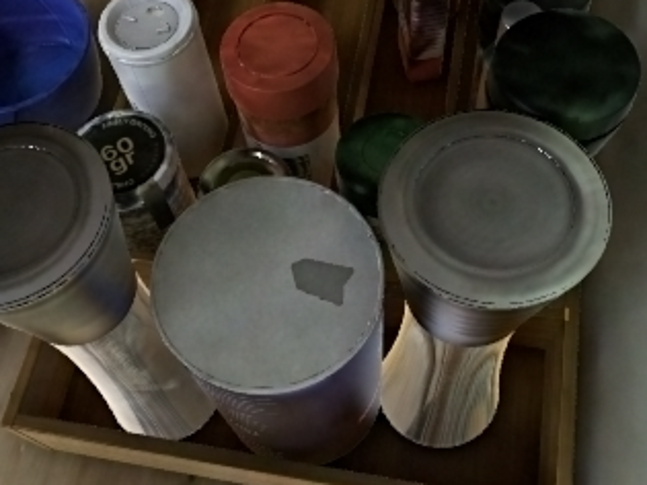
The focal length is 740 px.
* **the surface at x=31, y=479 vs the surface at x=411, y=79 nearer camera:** the surface at x=31, y=479
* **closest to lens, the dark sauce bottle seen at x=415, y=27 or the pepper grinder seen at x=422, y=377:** the pepper grinder
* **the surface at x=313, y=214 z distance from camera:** 10.8 inches
